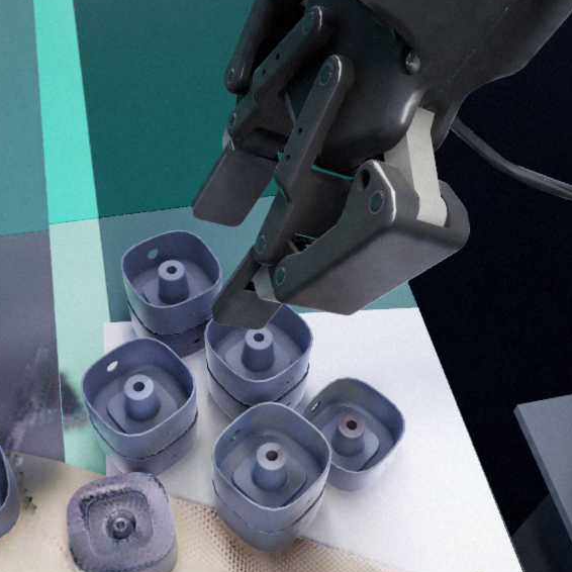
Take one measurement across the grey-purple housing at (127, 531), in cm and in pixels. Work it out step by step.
Physical size ≈ 7.9 cm
Edges: (68, 546), (173, 520)
Apparent size = √((173 − 68)² + (546 − 520)²) = 108 px
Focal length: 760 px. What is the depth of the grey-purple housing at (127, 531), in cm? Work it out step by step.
Depth = focal length × physical size ÷ apparent size = 760 × 7.9 ÷ 108 = 55.6 cm
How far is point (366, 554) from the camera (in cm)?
62.5
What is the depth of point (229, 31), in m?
1.032
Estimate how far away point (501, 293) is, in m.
1.752
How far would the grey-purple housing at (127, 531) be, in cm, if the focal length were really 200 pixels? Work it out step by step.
Depth = focal length × physical size ÷ apparent size = 200 × 7.9 ÷ 108 = 14.6 cm
